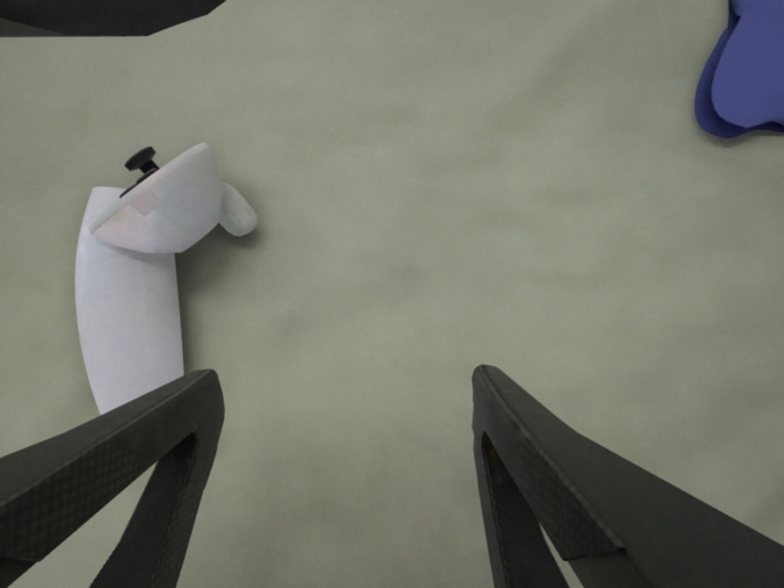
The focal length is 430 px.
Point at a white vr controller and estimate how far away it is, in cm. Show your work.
Pixel: (111, 276)
Endpoints: (89, 381), (205, 143)
Size in the image = √((205 - 89)² + (381 - 143)²) = 265 px
Real size ≈ 9.9 cm
Distance from the camera = focal length × real size / size in the image = 430 × 9.9 / 265 = 16.1 cm
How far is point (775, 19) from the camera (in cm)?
20.2
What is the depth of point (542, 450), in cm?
6.0
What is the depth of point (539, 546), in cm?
7.9
